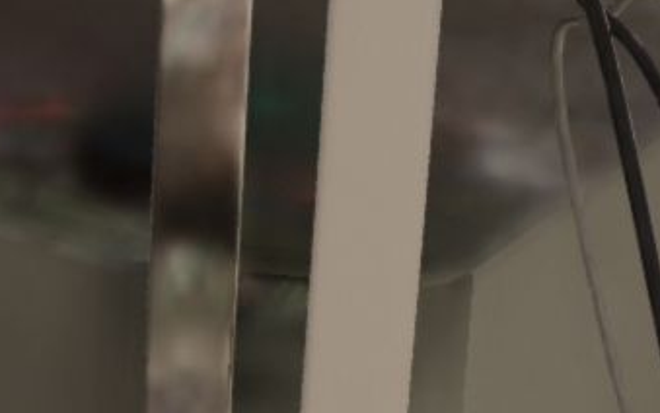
what depth is pixel (x=74, y=217) at
Roughly is fine. I'd say 2.0 m.
How far back from the lens is pixel (x=499, y=404)? Roughly is fine. Around 2.0 m.
What depth would a depth sensor at the camera report for pixel (x=294, y=30)? Roughly is fine. Its depth is about 2.1 m.
What is the distance between the camera and pixel (x=215, y=254)? Roughly is fine. About 1.9 m from the camera.
In this picture, how far from the camera is pixel (x=548, y=203)? Roughly is fine. I'd estimate 2.0 m.
If I'm looking through this camera, how far away is pixel (x=102, y=191)? Roughly is fine. Roughly 2.0 m.
What's the depth to pixel (x=458, y=12)? Roughly is fine. It's about 2.1 m away.
